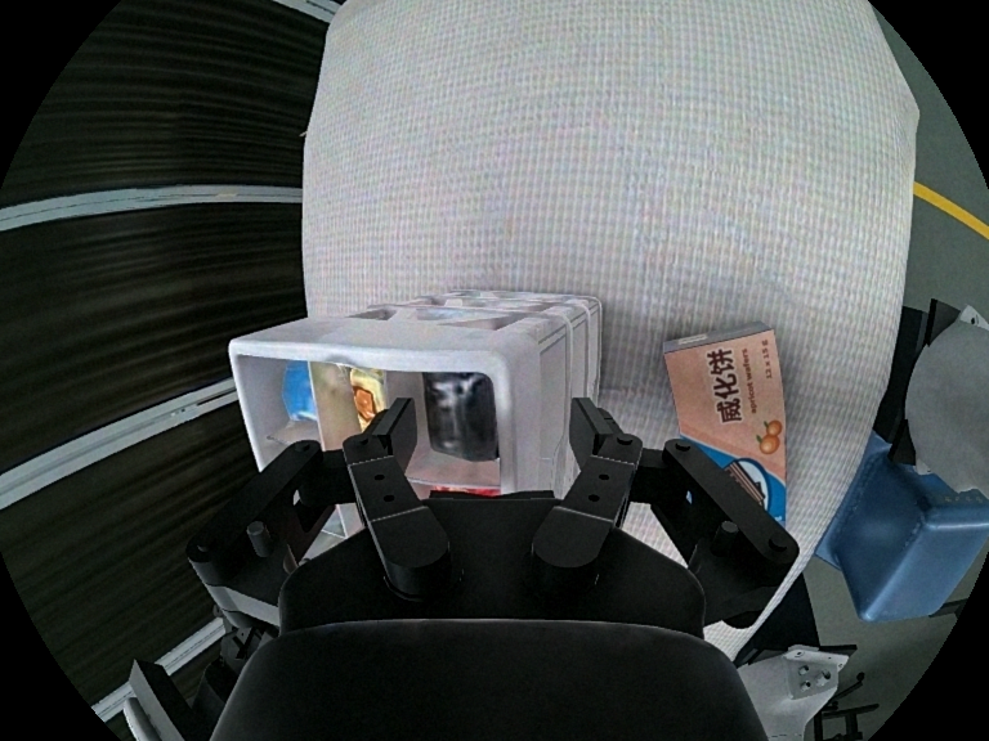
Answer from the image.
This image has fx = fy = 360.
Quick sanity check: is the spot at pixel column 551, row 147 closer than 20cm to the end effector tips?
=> no
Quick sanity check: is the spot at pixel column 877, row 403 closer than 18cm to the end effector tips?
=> no
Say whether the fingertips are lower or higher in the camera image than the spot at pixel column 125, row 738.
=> higher
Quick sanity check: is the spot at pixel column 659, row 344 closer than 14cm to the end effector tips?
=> no
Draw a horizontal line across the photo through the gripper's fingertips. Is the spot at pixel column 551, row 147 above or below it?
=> above
